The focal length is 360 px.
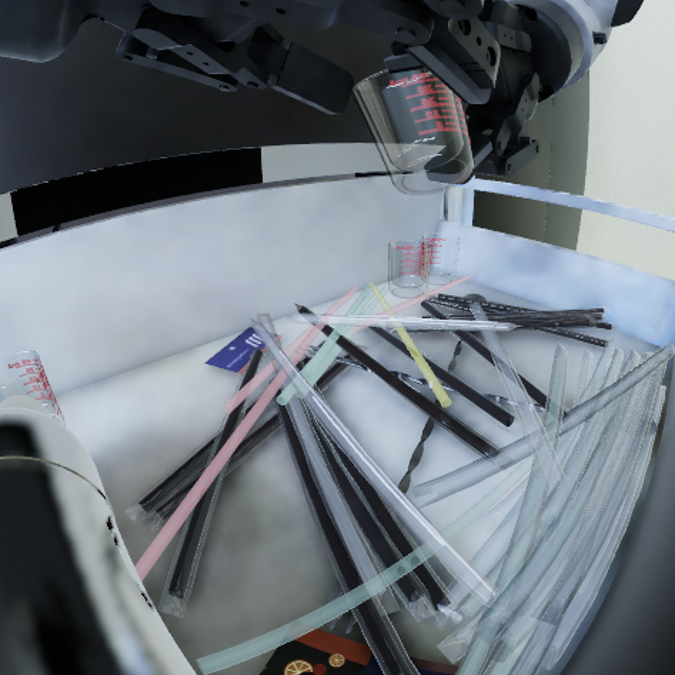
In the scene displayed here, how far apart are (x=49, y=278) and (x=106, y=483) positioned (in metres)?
0.139

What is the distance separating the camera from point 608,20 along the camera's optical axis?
0.152 metres

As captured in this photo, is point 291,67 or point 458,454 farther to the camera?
point 458,454

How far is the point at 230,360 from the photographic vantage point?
0.263 m

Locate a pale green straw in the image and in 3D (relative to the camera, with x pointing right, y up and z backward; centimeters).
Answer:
(396,570), at (2.0, -8.4, -11.2)

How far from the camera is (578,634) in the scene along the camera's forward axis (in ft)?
0.276

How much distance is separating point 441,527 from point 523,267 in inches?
11.99

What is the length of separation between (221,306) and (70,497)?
214 mm

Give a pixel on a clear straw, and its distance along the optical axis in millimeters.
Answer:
[547,550], 104 millimeters

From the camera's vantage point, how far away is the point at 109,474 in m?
0.166

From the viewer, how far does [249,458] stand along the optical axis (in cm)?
18.5

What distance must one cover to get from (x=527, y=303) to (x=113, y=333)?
0.382 metres

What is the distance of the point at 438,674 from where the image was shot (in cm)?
8.3

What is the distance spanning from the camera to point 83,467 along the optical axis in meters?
0.112

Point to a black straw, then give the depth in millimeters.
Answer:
[187, 558], 118 millimeters

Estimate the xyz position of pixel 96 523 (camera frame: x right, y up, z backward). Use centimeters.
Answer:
(-7.8, -6.3, -9.0)

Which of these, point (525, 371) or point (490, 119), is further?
point (525, 371)

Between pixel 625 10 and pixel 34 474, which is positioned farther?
pixel 625 10

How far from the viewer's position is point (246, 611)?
111 millimetres

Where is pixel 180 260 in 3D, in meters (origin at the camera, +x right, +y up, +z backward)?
(-0.118, 0.055, -0.251)
